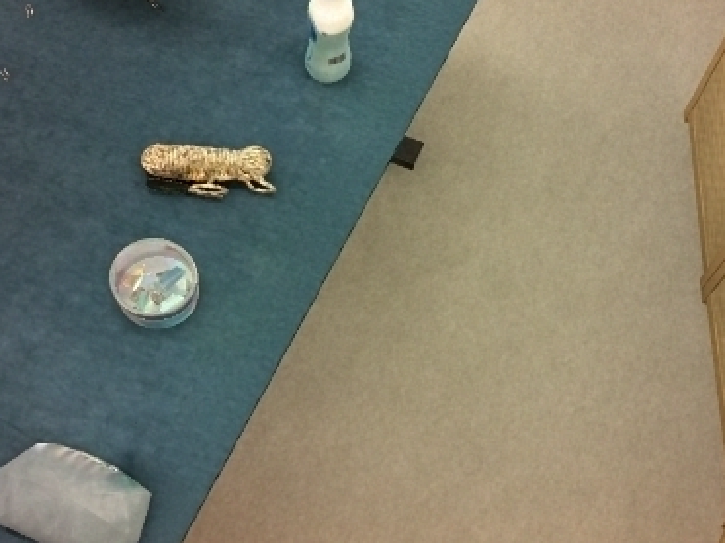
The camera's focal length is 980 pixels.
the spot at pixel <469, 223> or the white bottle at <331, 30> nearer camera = white bottle at <331, 30>
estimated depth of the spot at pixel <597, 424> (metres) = 2.0
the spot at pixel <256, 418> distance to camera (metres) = 2.0
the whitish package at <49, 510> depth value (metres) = 1.1
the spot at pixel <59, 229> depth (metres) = 1.3
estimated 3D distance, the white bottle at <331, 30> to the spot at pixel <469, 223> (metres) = 0.9
